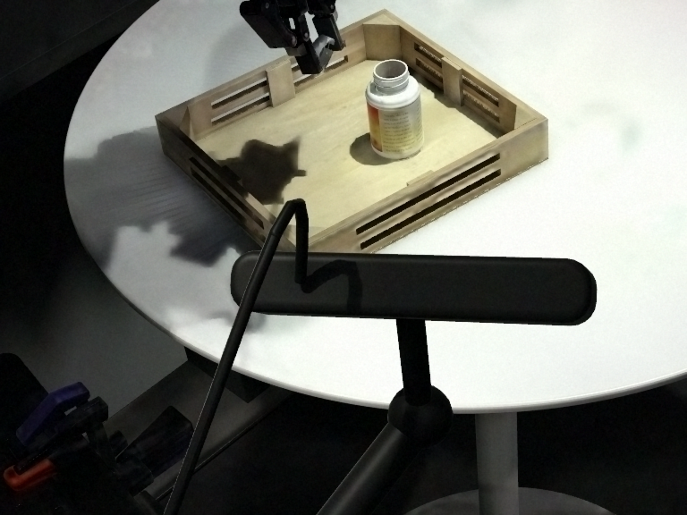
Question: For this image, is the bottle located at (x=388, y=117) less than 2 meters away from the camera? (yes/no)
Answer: Yes.

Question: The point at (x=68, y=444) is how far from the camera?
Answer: 1.3 meters.

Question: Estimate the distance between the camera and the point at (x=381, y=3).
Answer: 1.7 meters.

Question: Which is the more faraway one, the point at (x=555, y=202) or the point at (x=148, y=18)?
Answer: The point at (x=148, y=18).

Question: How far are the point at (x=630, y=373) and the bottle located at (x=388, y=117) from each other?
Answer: 0.4 meters.

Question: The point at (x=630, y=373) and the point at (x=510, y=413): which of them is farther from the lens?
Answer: The point at (x=510, y=413).

